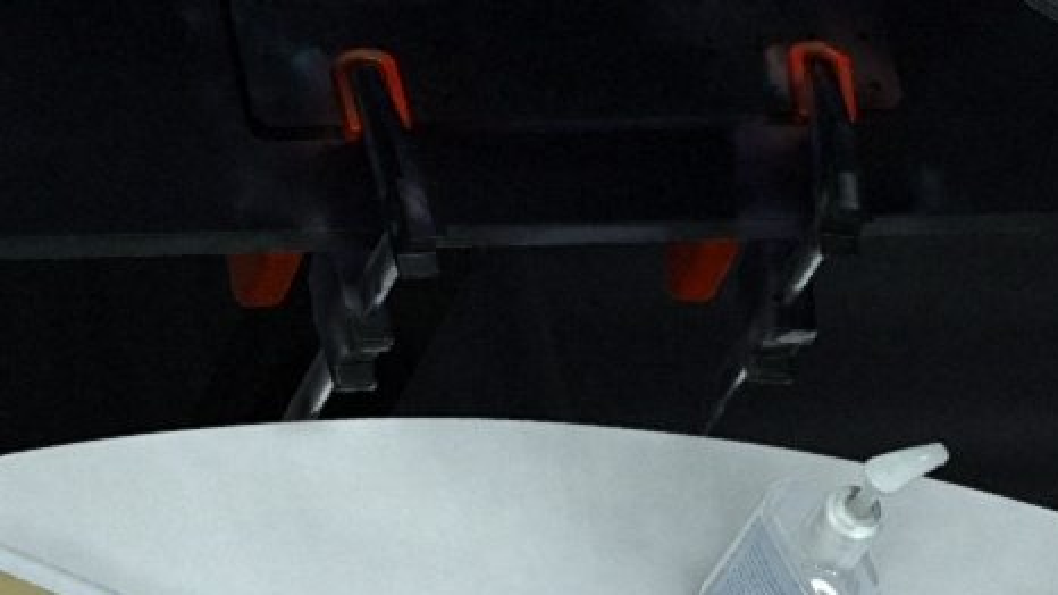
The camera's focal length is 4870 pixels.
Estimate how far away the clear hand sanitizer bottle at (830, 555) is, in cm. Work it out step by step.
Physical size: about 6.9 cm
Opposite edges: (756, 504), (883, 592)
Size in pixels = sqrt((883 - 756)^2 + (592 - 504)^2) = 155 px
Distance from the camera = focal length * physical size / size in pixels = 4870 * 6.9 / 155 = 216.8 cm
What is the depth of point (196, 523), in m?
2.157
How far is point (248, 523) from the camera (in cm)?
216.6
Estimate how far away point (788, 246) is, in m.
2.203
